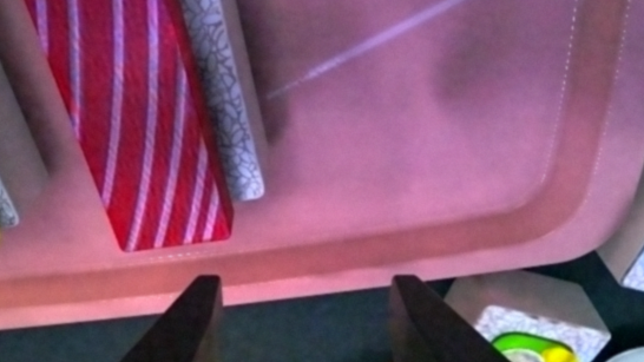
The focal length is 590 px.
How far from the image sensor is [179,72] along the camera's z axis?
108 millimetres

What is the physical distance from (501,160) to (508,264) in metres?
0.03

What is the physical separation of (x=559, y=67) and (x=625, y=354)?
96mm

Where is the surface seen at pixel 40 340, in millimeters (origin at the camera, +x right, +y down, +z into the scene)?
(-92, 52, 188)

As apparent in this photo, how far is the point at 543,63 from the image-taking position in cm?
14.4

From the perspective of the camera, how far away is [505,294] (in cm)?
16.3

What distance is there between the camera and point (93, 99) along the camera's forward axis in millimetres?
110

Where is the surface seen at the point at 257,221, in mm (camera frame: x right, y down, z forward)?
(-18, 11, 164)

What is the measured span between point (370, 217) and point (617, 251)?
0.06m

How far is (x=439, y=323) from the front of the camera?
0.09 m

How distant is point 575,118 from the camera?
0.15 metres

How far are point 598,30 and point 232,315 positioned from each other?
0.414ft

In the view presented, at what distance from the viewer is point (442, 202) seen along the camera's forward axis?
0.534 ft

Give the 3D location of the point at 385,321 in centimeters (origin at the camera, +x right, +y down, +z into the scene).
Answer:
(1.9, 4.4, 18.8)

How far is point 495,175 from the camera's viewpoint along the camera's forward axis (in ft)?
0.52

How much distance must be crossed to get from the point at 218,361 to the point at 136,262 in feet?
0.25

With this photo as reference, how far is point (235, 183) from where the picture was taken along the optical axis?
0.13 meters
